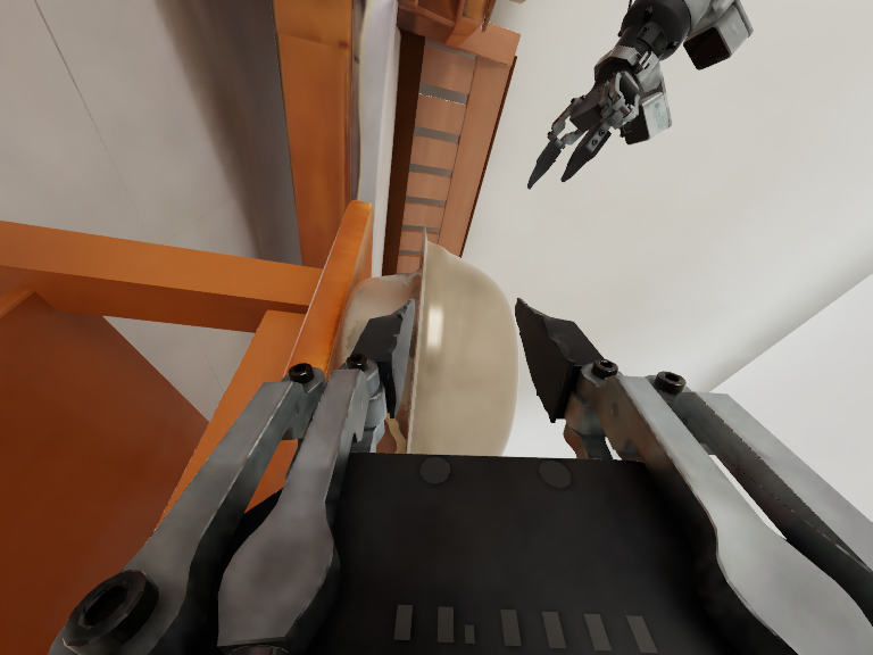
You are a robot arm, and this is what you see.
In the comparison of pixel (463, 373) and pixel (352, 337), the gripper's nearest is pixel (463, 373).
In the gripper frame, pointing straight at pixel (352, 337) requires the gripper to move down.
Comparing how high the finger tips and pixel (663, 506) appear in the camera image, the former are higher.
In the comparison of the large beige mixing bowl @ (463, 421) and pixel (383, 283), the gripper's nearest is the large beige mixing bowl @ (463, 421).
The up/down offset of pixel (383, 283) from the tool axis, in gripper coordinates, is 2.4 cm down.
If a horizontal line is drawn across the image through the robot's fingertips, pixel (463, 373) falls below it.
